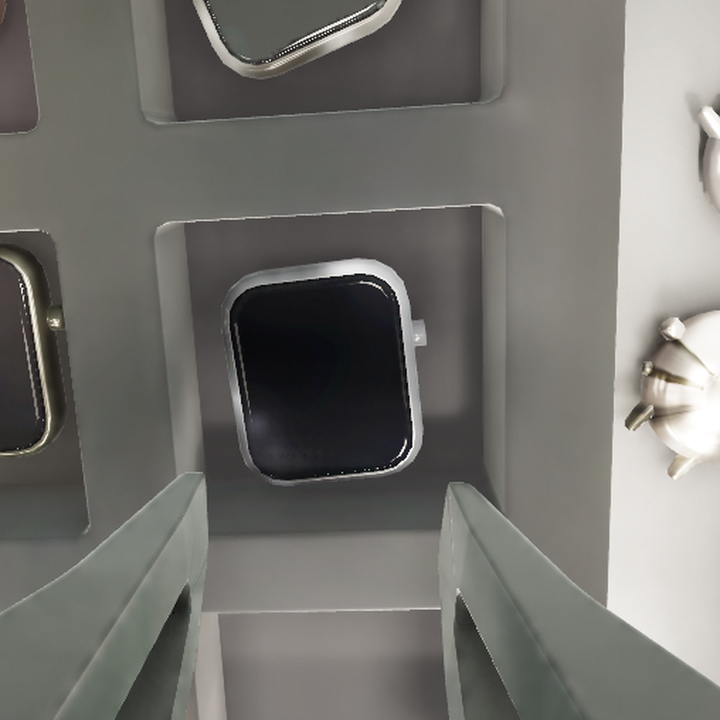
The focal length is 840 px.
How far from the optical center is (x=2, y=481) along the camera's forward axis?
0.182 meters

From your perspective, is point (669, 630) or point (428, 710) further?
point (669, 630)

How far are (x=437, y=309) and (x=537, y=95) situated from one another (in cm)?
5.0

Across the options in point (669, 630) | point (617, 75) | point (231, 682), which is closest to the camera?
point (617, 75)

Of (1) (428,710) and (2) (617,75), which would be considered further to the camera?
(1) (428,710)

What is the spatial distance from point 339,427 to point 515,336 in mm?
40

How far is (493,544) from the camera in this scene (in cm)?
9.1

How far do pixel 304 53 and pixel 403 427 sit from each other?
7.3 centimetres

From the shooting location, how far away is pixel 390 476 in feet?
0.590

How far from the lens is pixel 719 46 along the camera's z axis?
20.5 cm

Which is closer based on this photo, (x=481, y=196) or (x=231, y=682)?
(x=481, y=196)

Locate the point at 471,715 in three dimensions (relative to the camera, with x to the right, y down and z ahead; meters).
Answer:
(0.013, 0.041, 0.098)

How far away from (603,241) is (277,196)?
5.5 centimetres

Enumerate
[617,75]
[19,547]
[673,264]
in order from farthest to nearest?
[673,264]
[19,547]
[617,75]

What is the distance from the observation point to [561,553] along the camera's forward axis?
0.513 ft

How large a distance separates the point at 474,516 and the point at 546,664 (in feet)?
0.102

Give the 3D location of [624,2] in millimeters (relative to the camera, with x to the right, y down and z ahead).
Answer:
(41, -56, 133)

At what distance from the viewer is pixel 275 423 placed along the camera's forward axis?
166 millimetres

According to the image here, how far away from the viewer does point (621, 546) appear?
238 mm

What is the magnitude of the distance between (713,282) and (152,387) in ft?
0.485

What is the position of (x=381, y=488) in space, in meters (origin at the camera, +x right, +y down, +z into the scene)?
(0.004, 0.026, 0.174)

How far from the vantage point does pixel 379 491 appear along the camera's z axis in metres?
0.173

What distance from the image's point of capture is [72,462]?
18.1 centimetres
